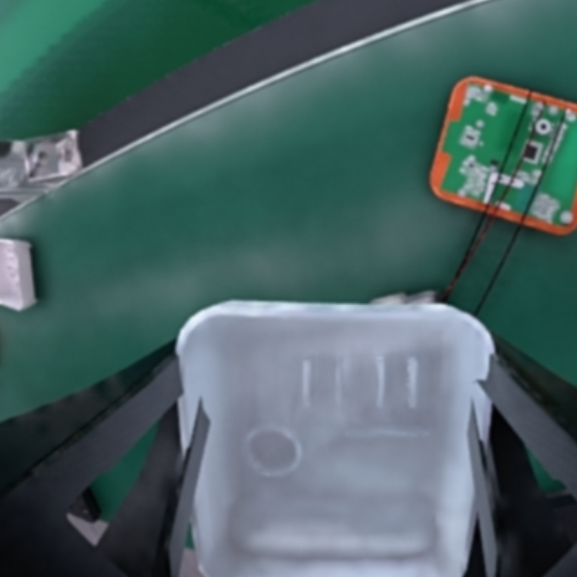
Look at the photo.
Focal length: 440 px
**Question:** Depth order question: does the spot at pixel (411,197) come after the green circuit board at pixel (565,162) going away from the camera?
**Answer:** Yep.

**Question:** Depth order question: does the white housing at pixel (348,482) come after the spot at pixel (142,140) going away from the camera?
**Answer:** Nope.

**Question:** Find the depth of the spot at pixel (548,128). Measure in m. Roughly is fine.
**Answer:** The depth is 0.16 metres.

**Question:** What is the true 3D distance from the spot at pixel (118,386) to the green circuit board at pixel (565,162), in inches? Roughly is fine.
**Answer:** Close to 8 inches.

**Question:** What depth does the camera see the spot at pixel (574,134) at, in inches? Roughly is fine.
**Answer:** It's roughly 6 inches from the lens.

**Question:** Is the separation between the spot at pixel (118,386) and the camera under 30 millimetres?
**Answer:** Nope.

